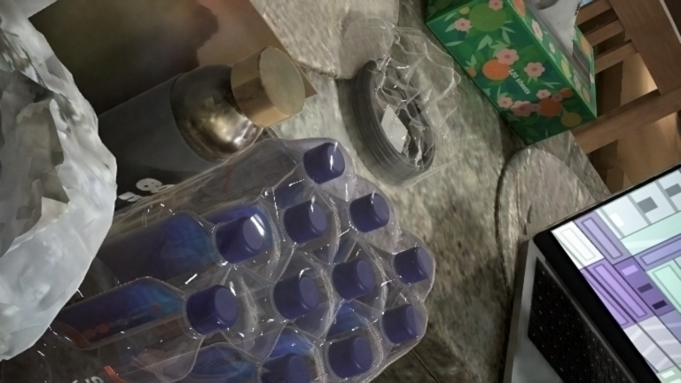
[request] Who is nearer to the camera, the point at (49, 258) or the green tissue box @ (486, 40)? Use a full sentence.
[reply] Comparing how far the point at (49, 258) and the green tissue box @ (486, 40) are from the camera, the nearer is the point at (49, 258).
[request] Which is closer to the camera if you compare the point at (660, 85) and the water bottle @ (115, 355)? Use a full sentence.
[reply] Weighing the point at (660, 85) against the water bottle @ (115, 355) for camera distance, the nearer is the water bottle @ (115, 355).
[request] Along the viewing direction, how far away is the point at (558, 57)? Use a full sentence.
[reply] The distance between the lens and the point at (558, 57) is 1.27 m.
[request] What is the depth value of the point at (533, 197)? Use a full sentence.
[reply] The distance from the camera to the point at (533, 197) is 1.31 m.
[request] Tell me how far into the scene the point at (39, 101) sits, measured from the camera. Use a full sentence.
[reply] Looking through the camera, the point at (39, 101) is about 0.57 m away.
[request] Tell me the distance from the viewpoint to the point at (587, 379). Use a full sentence.
[reply] The point at (587, 379) lies at roughly 1.24 m from the camera.
